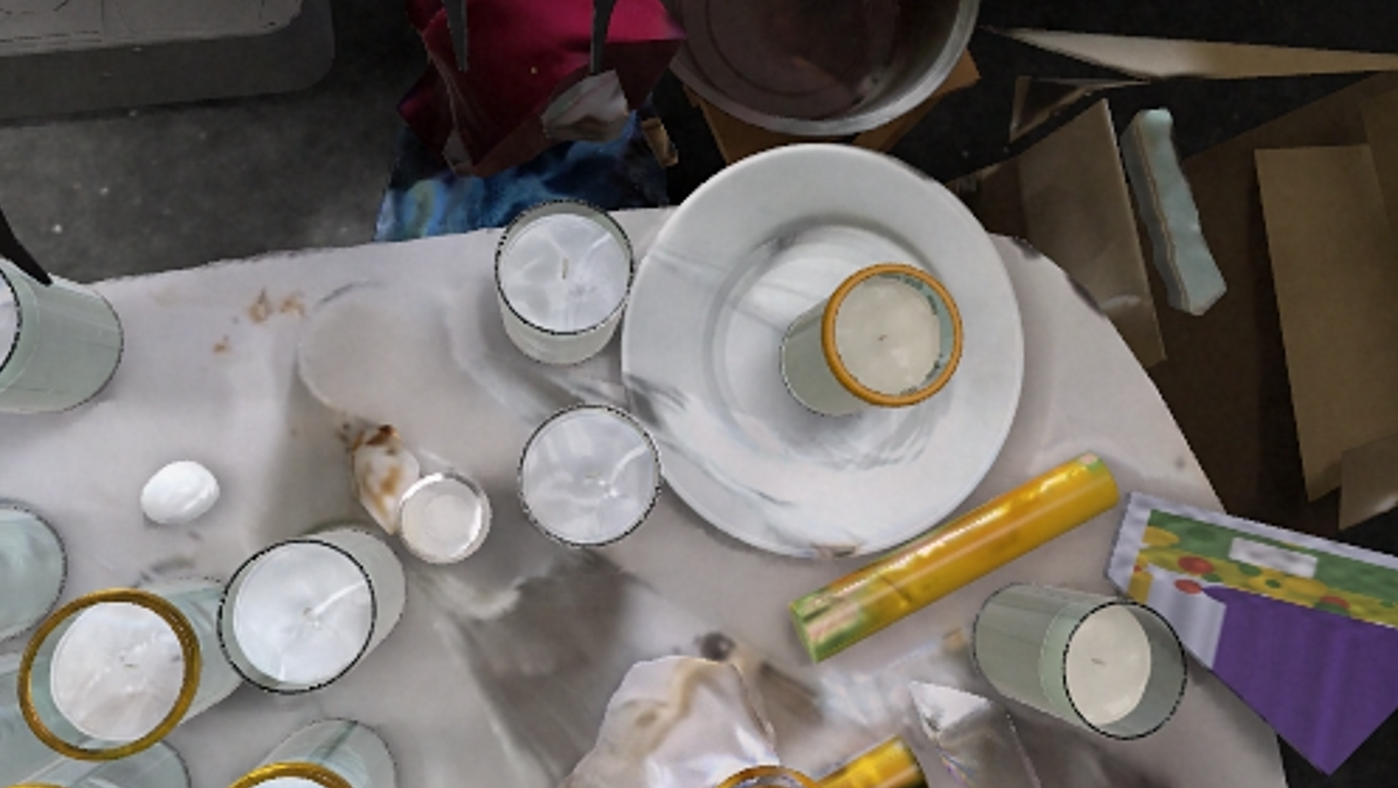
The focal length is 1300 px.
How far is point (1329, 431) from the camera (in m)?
1.434
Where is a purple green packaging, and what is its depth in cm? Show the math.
Pixel: (1281, 614)
Endpoints: (1271, 728), (1319, 537)
Apparent span = sqrt((1319 - 1271)^2 + (728 - 537)^2) = 197 px
Actual span ≈ 12.2 cm
Distance from the camera = focal length * actual span / apparent span = 1300 * 12.2 / 197 = 80.5 cm
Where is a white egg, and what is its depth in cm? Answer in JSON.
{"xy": [187, 502], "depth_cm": 70.3}
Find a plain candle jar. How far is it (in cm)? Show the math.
Pixel: (549, 285)
Endpoints: (495, 282), (632, 282)
Apparent span = 632 - 495 = 137 px
Actual span ≈ 7.0 cm
Distance from the camera = focal length * actual span / apparent span = 1300 * 7.0 / 137 = 66.4 cm
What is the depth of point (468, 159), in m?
0.931
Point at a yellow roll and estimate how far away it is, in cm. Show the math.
Pixel: (921, 561)
Endpoints: (799, 636), (1111, 472)
Apparent span = sqrt((1111 - 799)^2 + (636 - 472)^2) = 352 px
Actual span ≈ 21.6 cm
Distance from the camera = focal length * actual span / apparent span = 1300 * 21.6 / 352 = 79.8 cm
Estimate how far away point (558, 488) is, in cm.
66.2
